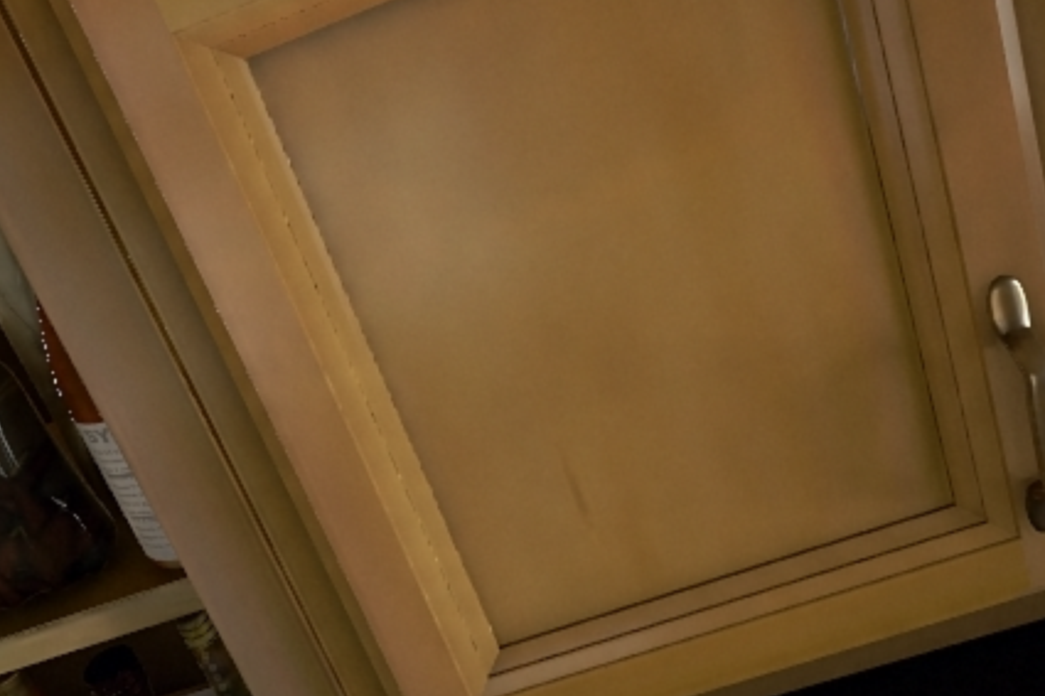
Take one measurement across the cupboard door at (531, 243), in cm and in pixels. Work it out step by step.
Physical size ≈ 32.3 cm
Edges: (214, 339), (1030, 94)
Apparent size = √((1030 − 214)² + (339 − 94)²) = 852 px
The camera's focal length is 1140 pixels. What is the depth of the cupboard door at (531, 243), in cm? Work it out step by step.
Distance from the camera = focal length × physical size / apparent size = 1140 × 32.3 / 852 = 43.2 cm
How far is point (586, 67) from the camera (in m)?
0.43
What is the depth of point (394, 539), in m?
0.50
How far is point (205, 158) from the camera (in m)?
0.43
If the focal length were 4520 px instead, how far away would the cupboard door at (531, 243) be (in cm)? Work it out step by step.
Distance from the camera = focal length × physical size / apparent size = 4520 × 32.3 / 852 = 171.4 cm
